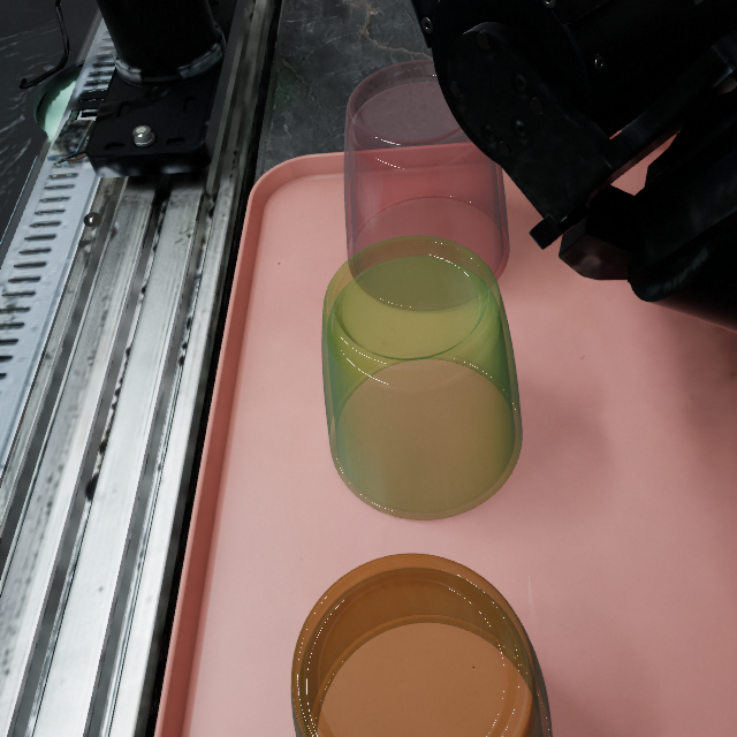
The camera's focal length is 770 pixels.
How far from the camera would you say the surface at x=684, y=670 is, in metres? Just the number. 0.272
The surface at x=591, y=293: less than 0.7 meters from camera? Yes
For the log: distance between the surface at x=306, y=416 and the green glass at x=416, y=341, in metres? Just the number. 0.107
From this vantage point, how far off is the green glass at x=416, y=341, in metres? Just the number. 0.261
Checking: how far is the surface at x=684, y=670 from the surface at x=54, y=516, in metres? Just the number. 0.266
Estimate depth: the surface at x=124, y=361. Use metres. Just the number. 0.404
